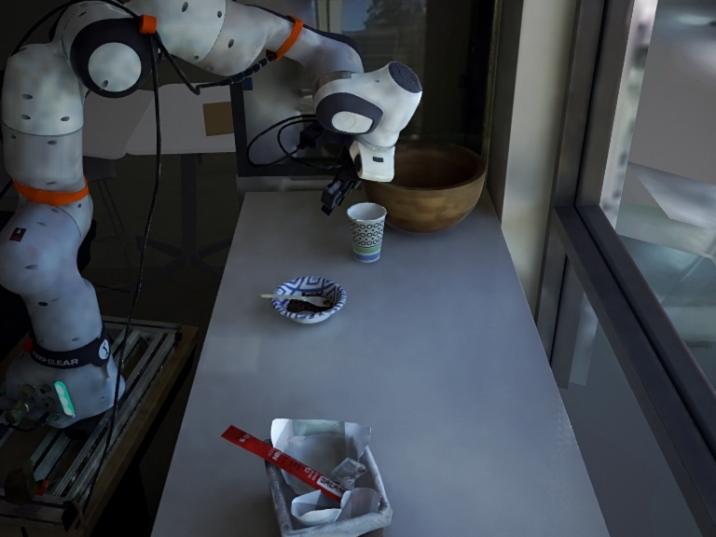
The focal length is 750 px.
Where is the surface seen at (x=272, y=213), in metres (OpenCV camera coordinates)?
(-0.218, -0.139, 1.923)

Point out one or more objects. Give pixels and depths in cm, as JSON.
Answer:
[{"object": "paper cup", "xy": [362, 229], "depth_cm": 165.4}, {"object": "small silvery packet", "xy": [342, 468], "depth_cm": 106.4}, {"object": "red sachet", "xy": [250, 443], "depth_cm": 107.7}, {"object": "patterned paper bowl", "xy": [337, 298], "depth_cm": 154.4}]

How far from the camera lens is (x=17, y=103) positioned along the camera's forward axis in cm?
103.8

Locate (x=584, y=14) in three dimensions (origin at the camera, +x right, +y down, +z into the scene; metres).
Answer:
(0.474, -0.532, 1.577)

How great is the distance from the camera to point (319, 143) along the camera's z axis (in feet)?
4.448

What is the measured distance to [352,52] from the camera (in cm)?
128.8

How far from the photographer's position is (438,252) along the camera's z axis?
1746 mm

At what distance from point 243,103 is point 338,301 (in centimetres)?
70.6

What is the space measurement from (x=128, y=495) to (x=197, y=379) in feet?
1.190

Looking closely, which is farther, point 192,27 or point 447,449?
point 447,449

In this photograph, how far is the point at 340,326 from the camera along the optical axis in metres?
1.498

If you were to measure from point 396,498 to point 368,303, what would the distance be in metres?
0.522

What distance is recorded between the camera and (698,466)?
109.4 cm

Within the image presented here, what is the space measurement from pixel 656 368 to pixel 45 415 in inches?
41.69

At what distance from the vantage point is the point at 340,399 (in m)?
1.313

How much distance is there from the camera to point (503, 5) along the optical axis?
5.918 ft

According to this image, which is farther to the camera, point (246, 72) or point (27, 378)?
point (27, 378)

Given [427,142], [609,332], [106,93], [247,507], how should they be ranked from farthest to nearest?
[427,142] > [609,332] > [247,507] > [106,93]
